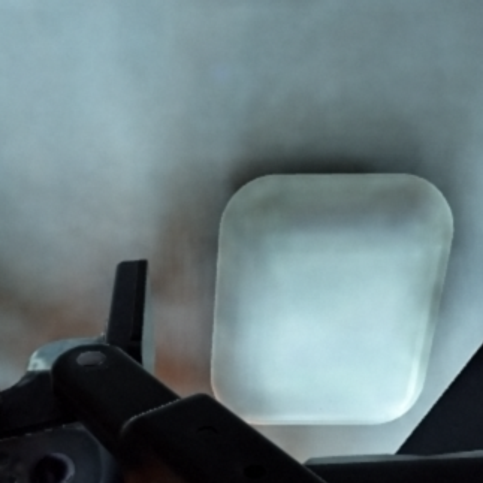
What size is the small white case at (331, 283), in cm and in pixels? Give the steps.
Real span ~ 5.0 cm
Endpoints: (331, 173), (331, 424)
Span in pixels = 424 - 173 = 251 px
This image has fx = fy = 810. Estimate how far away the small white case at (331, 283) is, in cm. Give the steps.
Distance from the camera = focal length * real span / span in pixels = 810 * 5.0 / 251 = 16.1 cm
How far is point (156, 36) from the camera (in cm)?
15.2
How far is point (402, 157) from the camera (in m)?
0.16
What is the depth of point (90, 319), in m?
0.18
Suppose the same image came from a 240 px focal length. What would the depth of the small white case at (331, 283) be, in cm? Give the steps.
Distance from the camera = focal length * real span / span in pixels = 240 * 5.0 / 251 = 4.8 cm
